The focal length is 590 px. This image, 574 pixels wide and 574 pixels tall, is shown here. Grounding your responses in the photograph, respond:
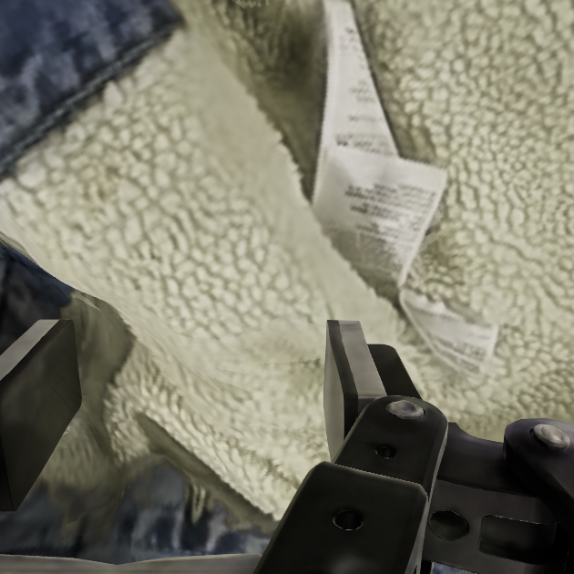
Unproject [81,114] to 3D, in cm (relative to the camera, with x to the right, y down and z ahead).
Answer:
(-5.2, -4.3, 14.7)

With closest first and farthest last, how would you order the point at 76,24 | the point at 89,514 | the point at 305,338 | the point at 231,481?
the point at 76,24 < the point at 305,338 < the point at 231,481 < the point at 89,514

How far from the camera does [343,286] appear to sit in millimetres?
192

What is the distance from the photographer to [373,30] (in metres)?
0.18

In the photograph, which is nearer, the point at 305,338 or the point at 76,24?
the point at 76,24

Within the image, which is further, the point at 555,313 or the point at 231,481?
the point at 231,481

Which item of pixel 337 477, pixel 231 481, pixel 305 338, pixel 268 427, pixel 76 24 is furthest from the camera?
pixel 231 481

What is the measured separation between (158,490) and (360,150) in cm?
16.3

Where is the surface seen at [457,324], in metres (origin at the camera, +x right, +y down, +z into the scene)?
(0.062, 0.014, 0.217)

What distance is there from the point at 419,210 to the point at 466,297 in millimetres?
43

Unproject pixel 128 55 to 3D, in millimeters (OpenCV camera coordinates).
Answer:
(-41, -60, 152)

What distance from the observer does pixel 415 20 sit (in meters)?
0.17

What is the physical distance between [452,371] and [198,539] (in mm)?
123

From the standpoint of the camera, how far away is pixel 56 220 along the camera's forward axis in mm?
149

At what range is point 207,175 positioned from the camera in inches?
6.14

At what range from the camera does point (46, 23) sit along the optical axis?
14.3 centimetres

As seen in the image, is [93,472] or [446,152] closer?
[446,152]

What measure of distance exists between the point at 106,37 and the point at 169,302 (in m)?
0.07

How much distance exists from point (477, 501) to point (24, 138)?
12.7cm

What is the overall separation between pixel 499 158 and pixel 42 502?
23.9 cm

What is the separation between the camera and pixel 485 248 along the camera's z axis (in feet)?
0.68

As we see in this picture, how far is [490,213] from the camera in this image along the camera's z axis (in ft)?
0.67

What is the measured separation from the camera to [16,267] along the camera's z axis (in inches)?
9.92
